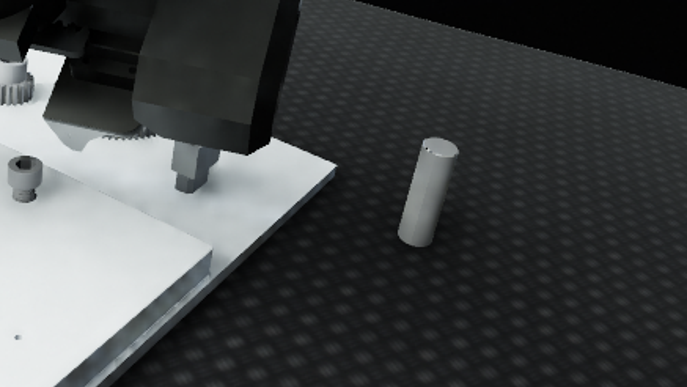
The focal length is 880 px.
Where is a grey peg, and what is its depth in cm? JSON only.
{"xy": [425, 178], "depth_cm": 38.7}
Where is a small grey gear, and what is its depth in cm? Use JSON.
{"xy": [8, 81], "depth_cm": 42.5}
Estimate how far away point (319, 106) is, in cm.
50.9
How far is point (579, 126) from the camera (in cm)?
55.4
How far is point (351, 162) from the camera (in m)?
0.458
